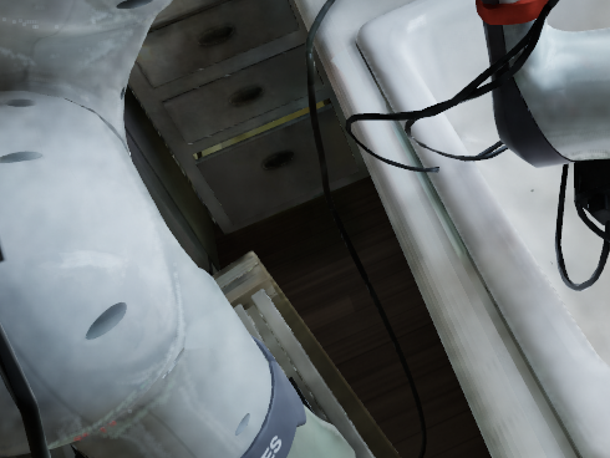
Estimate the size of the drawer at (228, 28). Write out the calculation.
Actual size ≈ 33.9 cm
Edge pixels: (139, 64), (288, 4)
Size in pixels = √((288 − 139)² + (64 − 4)²) = 161 px
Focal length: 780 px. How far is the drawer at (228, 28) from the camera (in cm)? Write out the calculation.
Distance = focal length × actual size ÷ size in pixels = 780 × 33.9 ÷ 161 = 164.2 cm
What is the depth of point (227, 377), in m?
0.426
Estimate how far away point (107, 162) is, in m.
0.321
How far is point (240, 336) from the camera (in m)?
0.450
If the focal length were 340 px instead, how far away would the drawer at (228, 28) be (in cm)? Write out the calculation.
Distance = focal length × actual size ÷ size in pixels = 340 × 33.9 ÷ 161 = 71.6 cm
